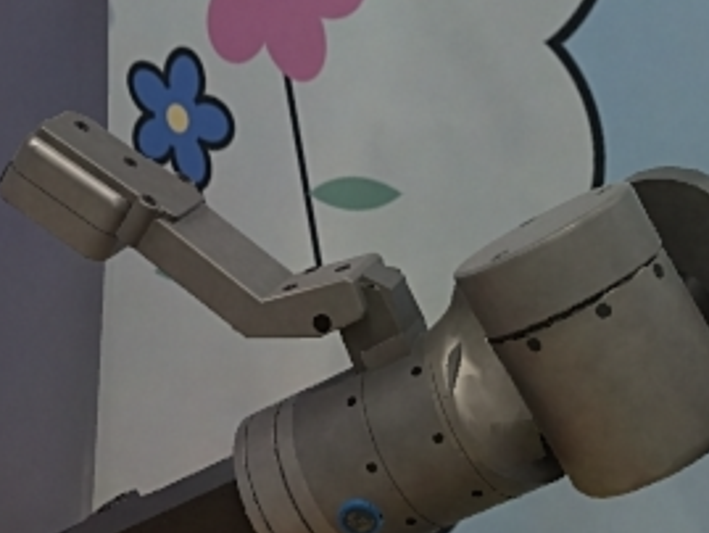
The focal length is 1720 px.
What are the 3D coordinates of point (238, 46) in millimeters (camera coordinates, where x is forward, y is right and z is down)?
(762, -51, -97)

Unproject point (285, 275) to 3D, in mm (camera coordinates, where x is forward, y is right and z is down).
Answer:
(545, -22, 3)

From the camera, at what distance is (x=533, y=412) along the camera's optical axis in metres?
0.504

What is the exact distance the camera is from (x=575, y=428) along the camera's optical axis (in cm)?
49.1

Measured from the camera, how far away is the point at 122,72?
2.659ft

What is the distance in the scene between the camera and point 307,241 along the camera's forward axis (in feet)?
2.525

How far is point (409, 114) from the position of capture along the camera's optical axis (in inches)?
28.19

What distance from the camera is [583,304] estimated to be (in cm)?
48.0

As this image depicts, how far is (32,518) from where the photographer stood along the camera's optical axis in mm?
893

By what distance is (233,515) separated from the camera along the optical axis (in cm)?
53.4

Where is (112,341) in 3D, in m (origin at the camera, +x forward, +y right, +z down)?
(0.869, -0.123, 0.038)

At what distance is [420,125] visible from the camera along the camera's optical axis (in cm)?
71.4
